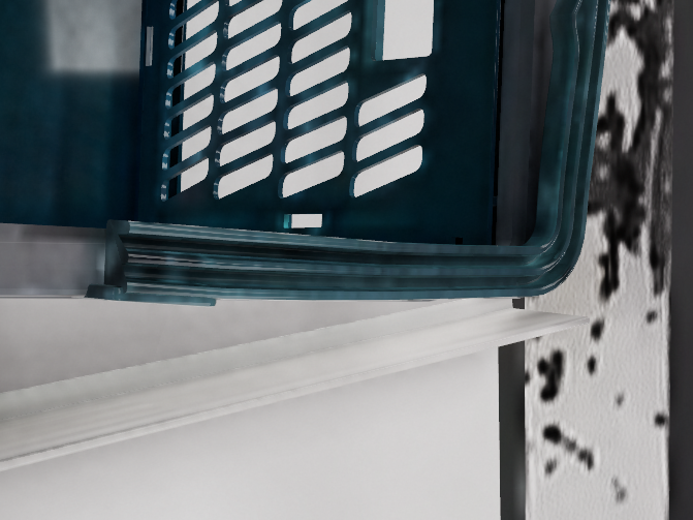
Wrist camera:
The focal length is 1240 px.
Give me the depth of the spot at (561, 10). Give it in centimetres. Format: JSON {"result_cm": 26.9}
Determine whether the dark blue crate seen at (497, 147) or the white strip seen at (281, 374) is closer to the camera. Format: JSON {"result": "dark blue crate"}
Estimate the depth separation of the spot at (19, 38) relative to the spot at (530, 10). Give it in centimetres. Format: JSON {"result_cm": 7.5}
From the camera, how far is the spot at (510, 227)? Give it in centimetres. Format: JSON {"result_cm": 28.2}
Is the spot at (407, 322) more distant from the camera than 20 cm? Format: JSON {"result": true}
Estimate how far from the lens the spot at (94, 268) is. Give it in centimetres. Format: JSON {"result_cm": 19.9}
